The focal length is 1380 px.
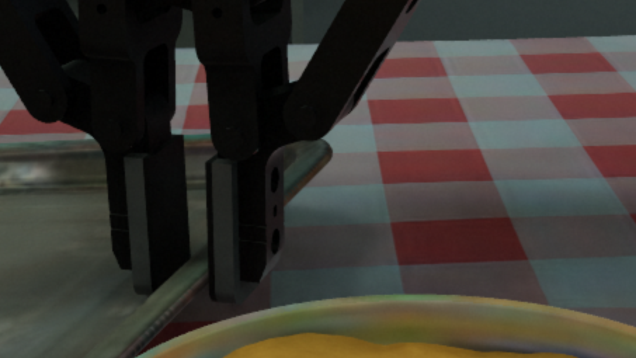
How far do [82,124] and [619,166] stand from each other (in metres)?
0.25

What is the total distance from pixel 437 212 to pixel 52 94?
0.18 m

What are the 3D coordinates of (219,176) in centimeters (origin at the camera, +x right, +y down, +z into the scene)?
(-2.3, -0.1, 32.6)

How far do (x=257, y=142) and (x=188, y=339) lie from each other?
0.08m

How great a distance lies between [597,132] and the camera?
564 mm

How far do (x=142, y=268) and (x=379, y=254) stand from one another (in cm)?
11.8

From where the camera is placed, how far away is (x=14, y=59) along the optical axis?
1.089 ft

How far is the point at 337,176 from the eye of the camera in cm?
51.6

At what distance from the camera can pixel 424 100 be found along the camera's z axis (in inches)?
24.36

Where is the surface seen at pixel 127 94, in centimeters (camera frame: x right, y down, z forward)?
(-4.5, -2.0, 32.6)

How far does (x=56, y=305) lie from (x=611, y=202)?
0.682ft

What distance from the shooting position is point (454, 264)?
0.43 m

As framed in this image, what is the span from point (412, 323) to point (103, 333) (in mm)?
106

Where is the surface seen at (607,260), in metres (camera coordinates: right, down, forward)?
(0.089, 0.025, 0.428)

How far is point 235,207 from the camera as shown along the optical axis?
32.9 cm

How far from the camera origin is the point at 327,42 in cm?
30.7

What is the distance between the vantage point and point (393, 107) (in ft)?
2.00

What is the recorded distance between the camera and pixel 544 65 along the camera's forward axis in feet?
2.23
